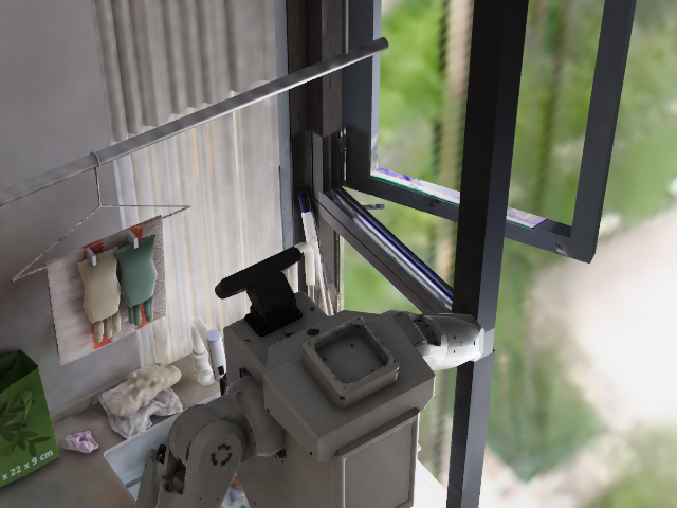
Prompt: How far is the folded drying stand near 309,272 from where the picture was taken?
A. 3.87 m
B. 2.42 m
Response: A

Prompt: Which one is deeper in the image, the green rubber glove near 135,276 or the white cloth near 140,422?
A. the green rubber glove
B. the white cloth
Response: B

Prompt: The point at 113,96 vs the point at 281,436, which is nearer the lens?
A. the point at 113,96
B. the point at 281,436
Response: B

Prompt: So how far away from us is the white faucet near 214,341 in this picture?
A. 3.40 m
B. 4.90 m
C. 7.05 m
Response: A

